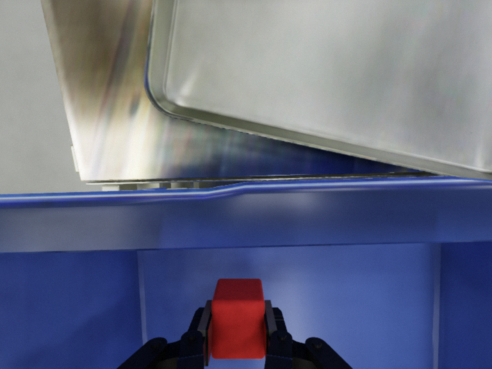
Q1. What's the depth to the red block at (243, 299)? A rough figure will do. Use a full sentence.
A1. In camera coordinates, the red block at (243, 299) has a depth of 0.15 meters.

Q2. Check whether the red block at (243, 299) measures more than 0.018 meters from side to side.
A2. Yep

